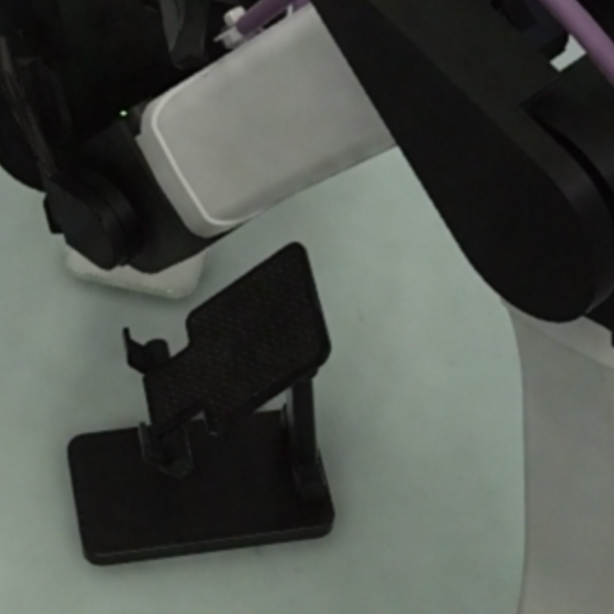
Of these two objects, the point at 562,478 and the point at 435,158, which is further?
the point at 562,478

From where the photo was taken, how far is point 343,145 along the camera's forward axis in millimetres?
817

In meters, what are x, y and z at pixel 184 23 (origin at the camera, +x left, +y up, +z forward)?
(0.052, 0.121, 1.066)

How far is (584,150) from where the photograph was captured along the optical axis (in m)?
0.705

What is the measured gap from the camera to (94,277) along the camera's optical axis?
1.223 metres

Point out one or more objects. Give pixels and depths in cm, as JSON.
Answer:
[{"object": "black phone stand", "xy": [274, 319], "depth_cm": 106.8}]

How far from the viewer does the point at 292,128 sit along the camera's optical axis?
0.834m

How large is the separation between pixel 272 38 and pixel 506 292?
135mm

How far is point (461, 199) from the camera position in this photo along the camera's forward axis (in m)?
0.738

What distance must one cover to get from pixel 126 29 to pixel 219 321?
0.179m

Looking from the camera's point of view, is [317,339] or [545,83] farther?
[317,339]

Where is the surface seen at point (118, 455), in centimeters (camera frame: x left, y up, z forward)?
(8.6, -6.8, 114.7)

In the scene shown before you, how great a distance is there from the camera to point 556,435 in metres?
0.809

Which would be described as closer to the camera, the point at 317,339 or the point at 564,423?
the point at 564,423

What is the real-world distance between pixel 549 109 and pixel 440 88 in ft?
0.103

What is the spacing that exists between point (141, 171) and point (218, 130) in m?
0.051

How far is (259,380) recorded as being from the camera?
105.7cm

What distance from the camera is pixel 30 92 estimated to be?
961mm
